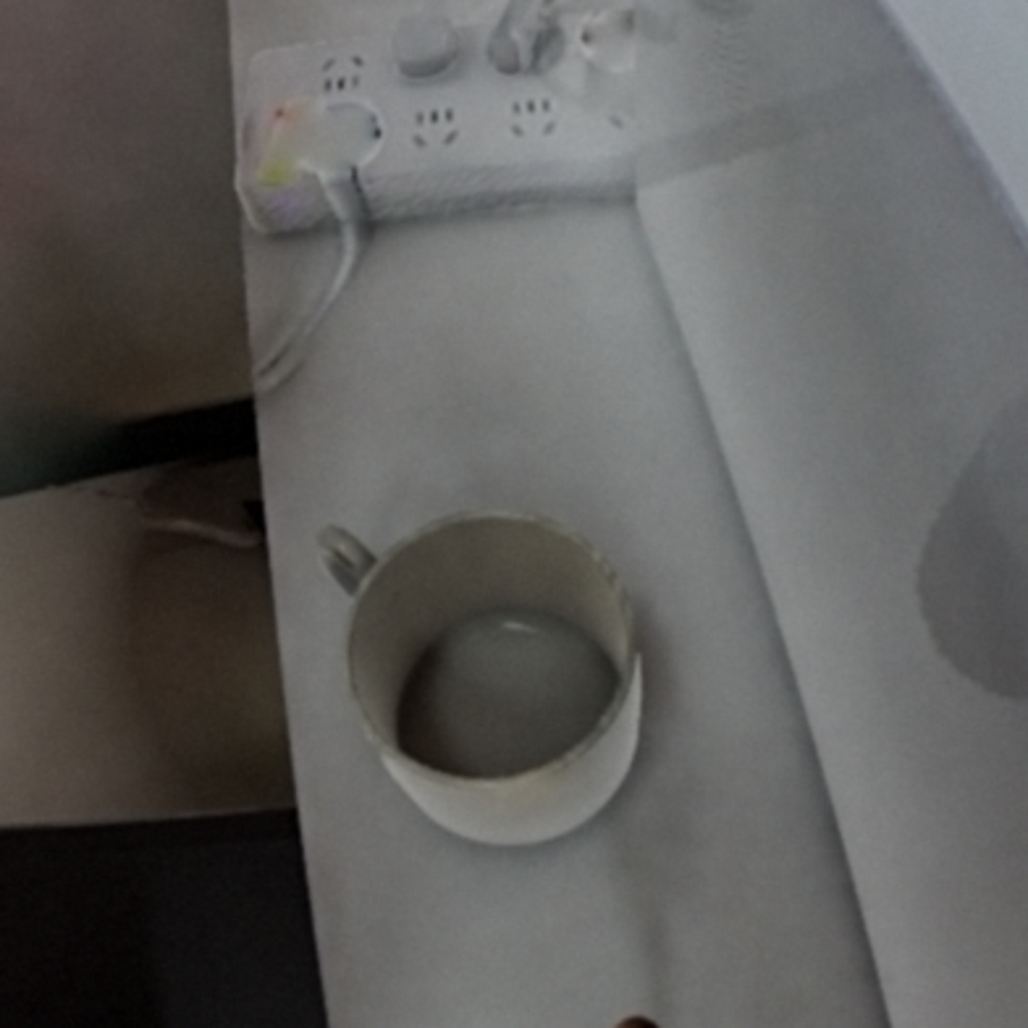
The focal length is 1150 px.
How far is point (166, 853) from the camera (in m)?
0.869
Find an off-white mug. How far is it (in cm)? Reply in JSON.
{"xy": [481, 628], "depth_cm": 40.1}
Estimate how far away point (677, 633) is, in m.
0.397
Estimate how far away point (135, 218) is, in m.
0.987
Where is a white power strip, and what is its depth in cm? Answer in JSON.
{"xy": [465, 82], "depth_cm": 49.3}
